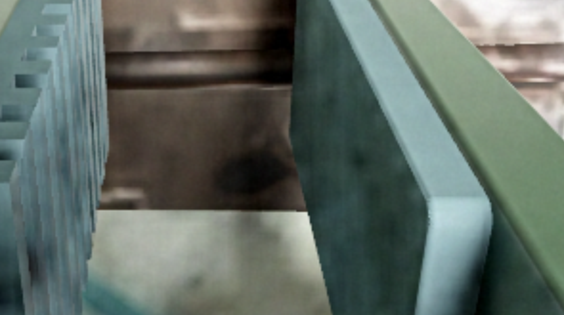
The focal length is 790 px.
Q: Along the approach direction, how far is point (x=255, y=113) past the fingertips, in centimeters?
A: 0.8 cm
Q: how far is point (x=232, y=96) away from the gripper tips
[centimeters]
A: 1.4 cm
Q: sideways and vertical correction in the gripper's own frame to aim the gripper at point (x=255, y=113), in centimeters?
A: right 0.7 cm; down 1.3 cm
